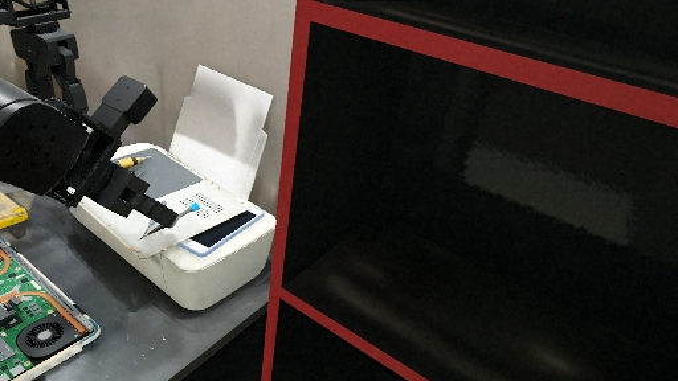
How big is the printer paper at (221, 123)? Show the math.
True size ≈ 20.5 cm
Opposite edges: (205, 175), (235, 80)
Size in the image = sqrt((235 - 205)^2 + (175 - 80)^2) = 100 px
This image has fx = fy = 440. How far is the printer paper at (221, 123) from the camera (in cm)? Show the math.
Distance from the camera = focal length * true size / size in the image = 440 * 20.5 / 100 = 90.2 cm
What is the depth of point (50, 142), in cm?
39.5
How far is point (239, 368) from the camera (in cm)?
83.5
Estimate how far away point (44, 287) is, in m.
0.714
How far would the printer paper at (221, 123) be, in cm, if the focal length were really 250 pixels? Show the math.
Distance from the camera = focal length * true size / size in the image = 250 * 20.5 / 100 = 51.2 cm
